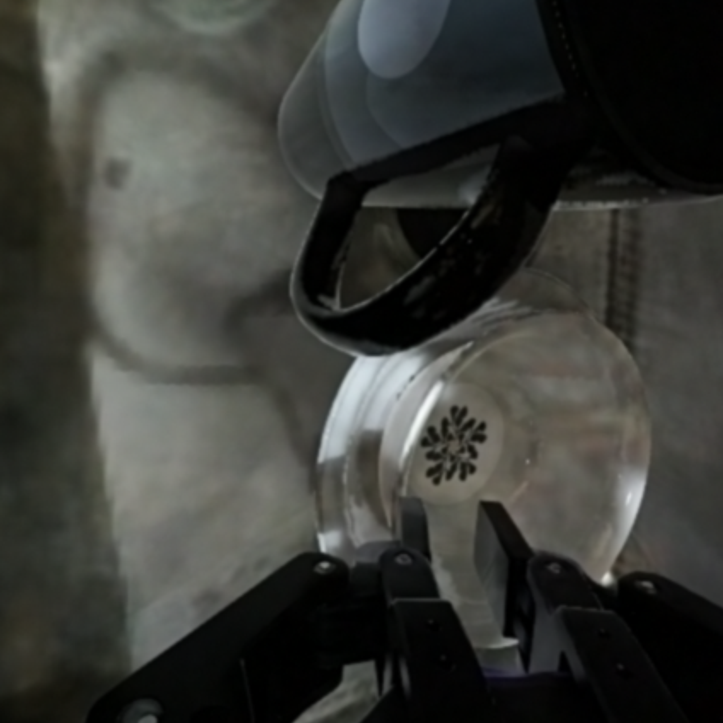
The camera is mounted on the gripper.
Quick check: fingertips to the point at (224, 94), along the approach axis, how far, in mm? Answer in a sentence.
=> In the pointing direction, the distance still to close between the jaws and the point at (224, 94) is 63 millimetres.
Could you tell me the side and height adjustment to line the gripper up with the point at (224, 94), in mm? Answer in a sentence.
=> To face the point at (224, 94) head-on, the hand should translate 82 millimetres to the left and 150 millimetres up.
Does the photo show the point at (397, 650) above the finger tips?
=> No.
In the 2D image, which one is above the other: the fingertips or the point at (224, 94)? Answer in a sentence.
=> The point at (224, 94) appears above the fingertips in the 2D image.
